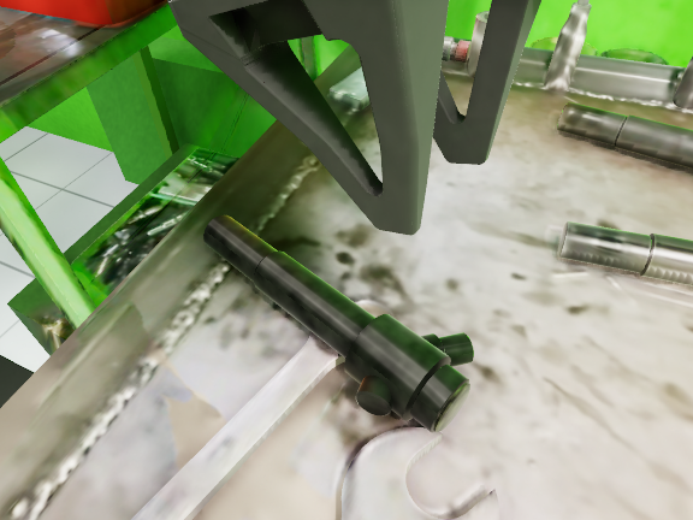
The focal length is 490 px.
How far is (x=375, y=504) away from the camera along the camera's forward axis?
186 mm

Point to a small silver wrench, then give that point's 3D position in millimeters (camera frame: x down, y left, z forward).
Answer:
(244,441), at (76, 43, 207)

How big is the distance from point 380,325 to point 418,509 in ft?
0.236

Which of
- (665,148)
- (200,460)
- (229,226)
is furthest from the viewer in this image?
(665,148)

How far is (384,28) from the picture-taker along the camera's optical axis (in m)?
0.086

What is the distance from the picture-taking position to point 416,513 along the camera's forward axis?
0.601ft

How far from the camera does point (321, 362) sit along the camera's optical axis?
0.232m

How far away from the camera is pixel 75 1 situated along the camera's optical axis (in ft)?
1.548

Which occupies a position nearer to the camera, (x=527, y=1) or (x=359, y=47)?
(x=359, y=47)

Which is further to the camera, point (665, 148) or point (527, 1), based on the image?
point (665, 148)

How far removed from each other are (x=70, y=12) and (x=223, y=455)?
19.07 inches

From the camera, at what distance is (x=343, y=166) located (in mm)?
134

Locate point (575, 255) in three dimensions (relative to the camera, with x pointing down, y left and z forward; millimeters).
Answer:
(-2, -126, 273)

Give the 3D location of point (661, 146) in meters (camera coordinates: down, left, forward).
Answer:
(-0.076, -0.210, 0.333)

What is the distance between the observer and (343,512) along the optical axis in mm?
184

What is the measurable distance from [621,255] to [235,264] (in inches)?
8.08

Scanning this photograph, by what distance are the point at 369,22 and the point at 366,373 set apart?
0.151m

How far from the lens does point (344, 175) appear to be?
0.450 ft
